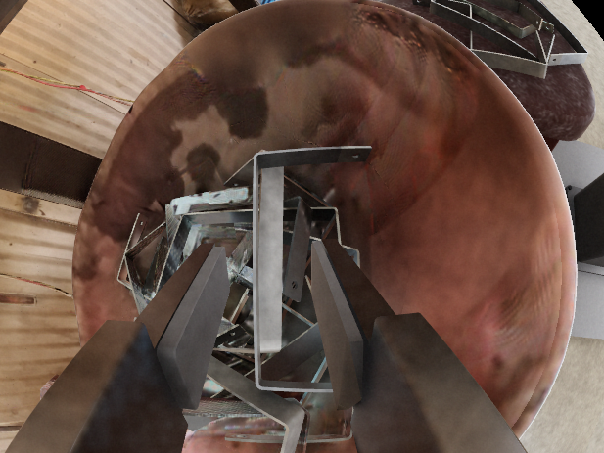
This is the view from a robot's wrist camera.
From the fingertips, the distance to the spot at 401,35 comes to 14.3 centimeters.
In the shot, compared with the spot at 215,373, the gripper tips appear higher.
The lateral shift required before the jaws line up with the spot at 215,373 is 3.4 centimeters to the left.
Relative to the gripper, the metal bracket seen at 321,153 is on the right.
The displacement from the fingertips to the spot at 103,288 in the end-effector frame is 20.2 centimeters to the left, 10.1 centimeters down and 16.4 centimeters forward.
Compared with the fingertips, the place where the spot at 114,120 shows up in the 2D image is higher.
